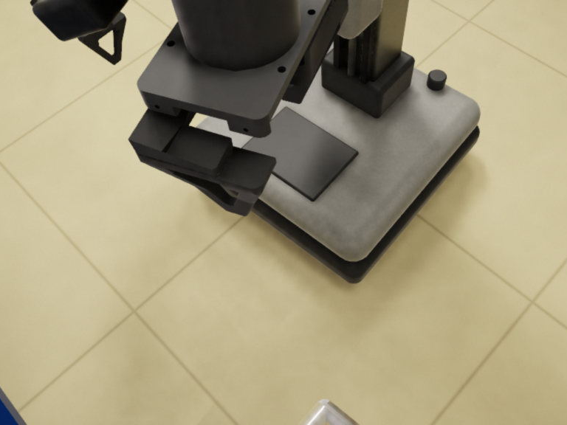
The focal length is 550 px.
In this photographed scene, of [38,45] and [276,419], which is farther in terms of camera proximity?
[38,45]

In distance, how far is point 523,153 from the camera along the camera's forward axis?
1.317 m

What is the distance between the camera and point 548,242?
3.925 ft

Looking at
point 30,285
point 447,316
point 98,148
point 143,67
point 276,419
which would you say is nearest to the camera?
point 276,419

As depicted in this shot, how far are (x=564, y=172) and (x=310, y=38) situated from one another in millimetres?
1213

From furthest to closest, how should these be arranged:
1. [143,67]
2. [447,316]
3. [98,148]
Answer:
[143,67] > [98,148] > [447,316]

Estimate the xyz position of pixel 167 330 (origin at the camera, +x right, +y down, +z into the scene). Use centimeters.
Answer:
(-24.3, 25.0, 116.4)

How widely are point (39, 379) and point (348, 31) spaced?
2.985ft

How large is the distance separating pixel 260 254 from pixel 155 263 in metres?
0.239

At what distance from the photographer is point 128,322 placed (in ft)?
3.870

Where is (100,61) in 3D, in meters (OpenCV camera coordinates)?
(-0.519, -0.428, 1.570)

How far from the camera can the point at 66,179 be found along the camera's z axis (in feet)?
4.515

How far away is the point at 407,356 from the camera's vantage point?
1.098 meters

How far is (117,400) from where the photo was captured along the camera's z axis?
1.101 meters

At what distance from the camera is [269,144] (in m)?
1.136

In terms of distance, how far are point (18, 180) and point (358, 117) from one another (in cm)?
85.7

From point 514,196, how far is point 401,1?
1.803 ft

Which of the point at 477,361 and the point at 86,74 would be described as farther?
the point at 86,74

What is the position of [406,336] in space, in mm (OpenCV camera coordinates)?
(254, 255, 1118)

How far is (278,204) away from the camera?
1.101 meters

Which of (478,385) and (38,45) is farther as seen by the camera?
(38,45)

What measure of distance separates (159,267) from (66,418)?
0.351 meters

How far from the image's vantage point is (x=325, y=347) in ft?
3.673
